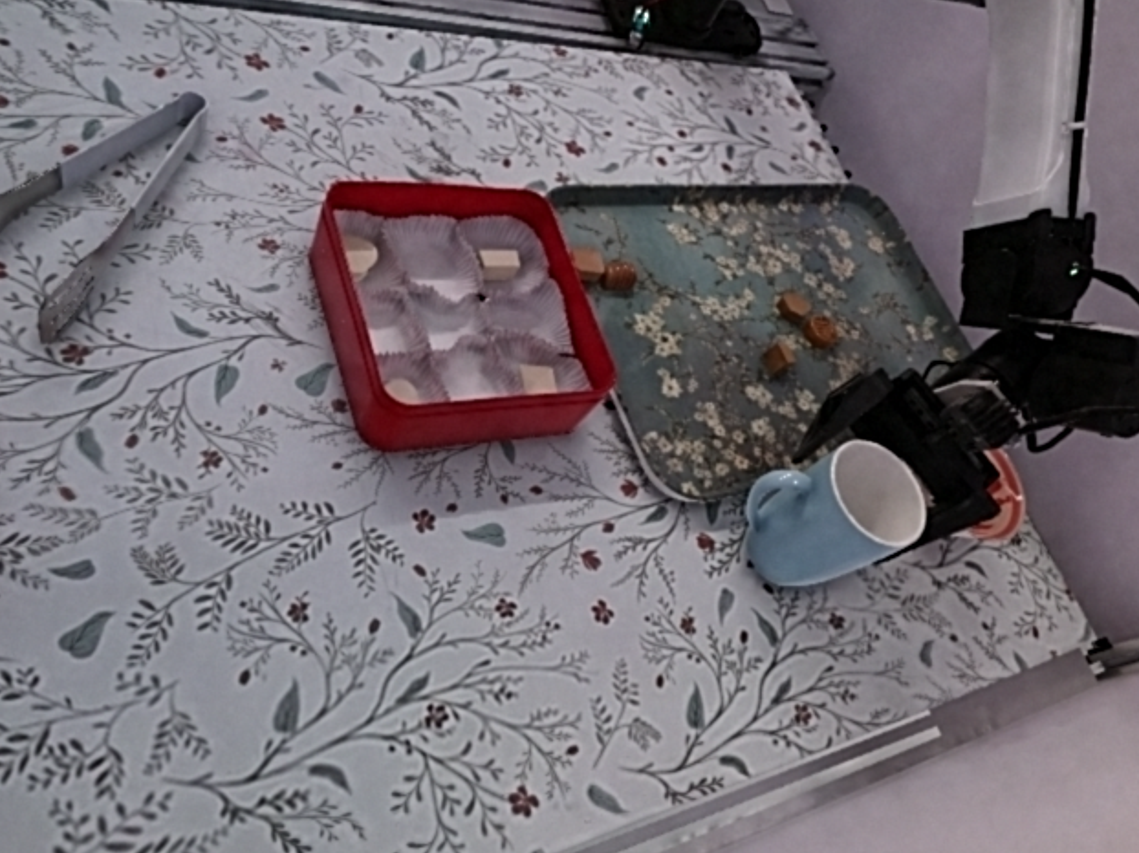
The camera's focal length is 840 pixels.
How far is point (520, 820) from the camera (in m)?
0.515
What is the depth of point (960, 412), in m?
0.531
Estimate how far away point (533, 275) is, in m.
0.679
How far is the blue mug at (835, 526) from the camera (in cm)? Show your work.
Physical size ≈ 8.1 cm
Opposite edges: (812, 465), (853, 570)
Size in pixels = √((853 − 812)² + (570 − 465)²) = 113 px
Distance = focal length × physical size ÷ size in pixels = 840 × 8.1 ÷ 113 = 60.2 cm
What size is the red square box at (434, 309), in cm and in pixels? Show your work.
Physical size ≈ 19.6 cm
Opposite edges: (326, 321), (585, 294)
Size in pixels = √((585 − 326)² + (321 − 294)²) = 260 px
